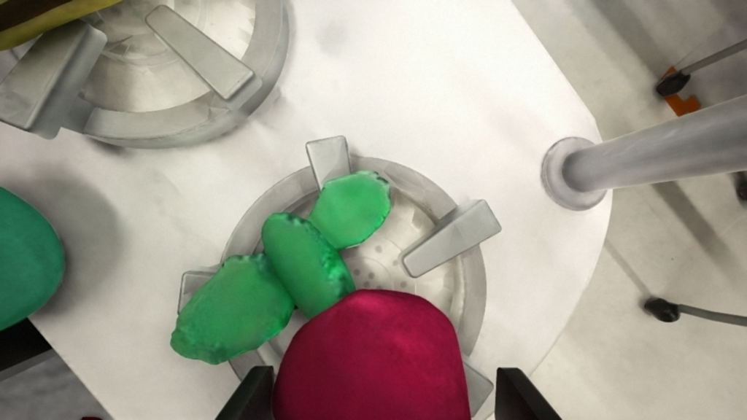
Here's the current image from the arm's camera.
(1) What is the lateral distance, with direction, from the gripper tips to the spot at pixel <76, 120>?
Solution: About 12.9 cm left, I think.
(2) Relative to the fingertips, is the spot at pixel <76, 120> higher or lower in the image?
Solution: The spot at pixel <76, 120> is higher in the image.
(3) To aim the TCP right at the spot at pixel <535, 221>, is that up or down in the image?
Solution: In the picture, up.
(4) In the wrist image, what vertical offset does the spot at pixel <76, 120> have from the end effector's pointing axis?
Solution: Should be 9.6 cm up.
